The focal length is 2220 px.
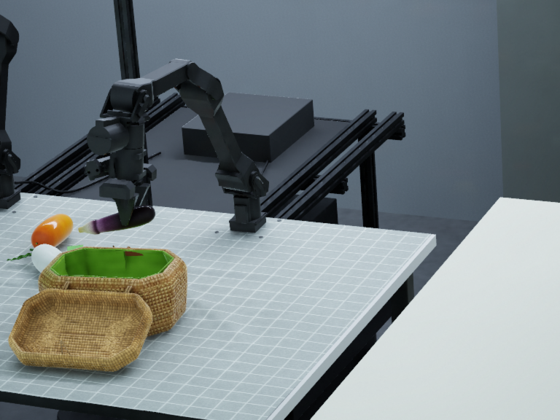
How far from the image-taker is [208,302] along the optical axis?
4.398 m

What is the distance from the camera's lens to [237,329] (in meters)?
4.272

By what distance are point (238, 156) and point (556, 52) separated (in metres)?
1.400

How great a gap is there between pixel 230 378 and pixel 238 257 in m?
0.562

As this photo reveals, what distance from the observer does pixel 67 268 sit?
4.405m

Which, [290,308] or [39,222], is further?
[39,222]

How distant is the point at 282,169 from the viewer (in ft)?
16.900

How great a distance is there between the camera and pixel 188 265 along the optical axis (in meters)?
4.579

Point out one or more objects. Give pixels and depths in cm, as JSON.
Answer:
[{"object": "dark purple eggplant", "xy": [99, 224], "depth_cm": 436.5}, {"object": "brown wicker basket", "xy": [141, 302], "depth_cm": 419.4}, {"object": "orange mango", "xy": [60, 230], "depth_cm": 469.0}]

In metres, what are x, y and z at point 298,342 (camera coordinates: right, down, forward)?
(0.035, 0.251, 4.201)

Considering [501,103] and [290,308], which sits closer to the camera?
[290,308]

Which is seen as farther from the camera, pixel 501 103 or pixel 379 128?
pixel 501 103

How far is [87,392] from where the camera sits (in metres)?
4.068

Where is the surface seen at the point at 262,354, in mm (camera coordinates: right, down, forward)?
(-34, 271, 4169)

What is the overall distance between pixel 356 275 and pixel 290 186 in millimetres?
559

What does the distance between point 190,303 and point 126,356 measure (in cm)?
31.1

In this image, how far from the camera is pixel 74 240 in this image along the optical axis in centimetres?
474.4

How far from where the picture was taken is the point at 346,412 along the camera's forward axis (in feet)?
12.915
